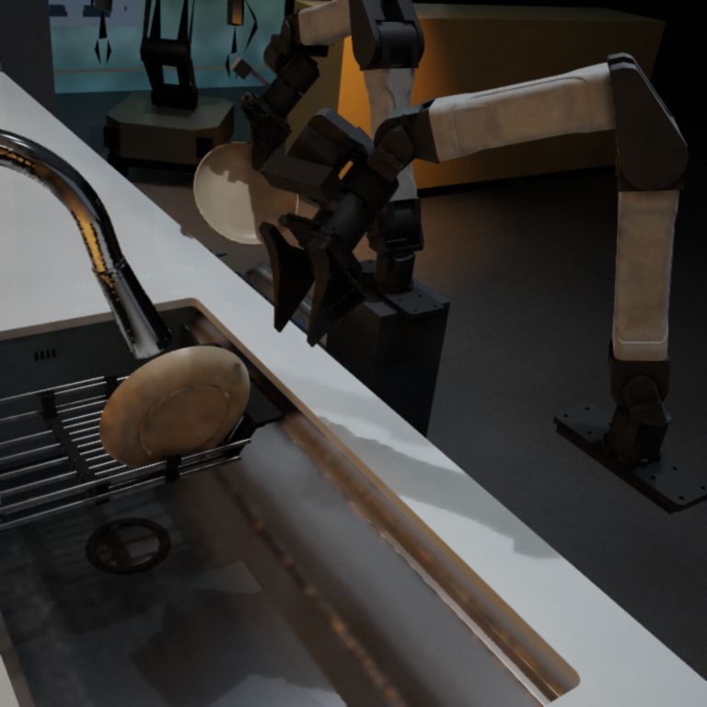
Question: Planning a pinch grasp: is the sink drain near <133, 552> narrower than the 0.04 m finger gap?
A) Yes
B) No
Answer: B

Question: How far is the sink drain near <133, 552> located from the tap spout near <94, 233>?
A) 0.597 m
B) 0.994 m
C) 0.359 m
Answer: A

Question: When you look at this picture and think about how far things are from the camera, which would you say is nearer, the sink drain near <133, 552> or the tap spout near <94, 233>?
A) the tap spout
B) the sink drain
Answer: A

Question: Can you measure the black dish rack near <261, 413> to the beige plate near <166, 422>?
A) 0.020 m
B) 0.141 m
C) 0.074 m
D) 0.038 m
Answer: B

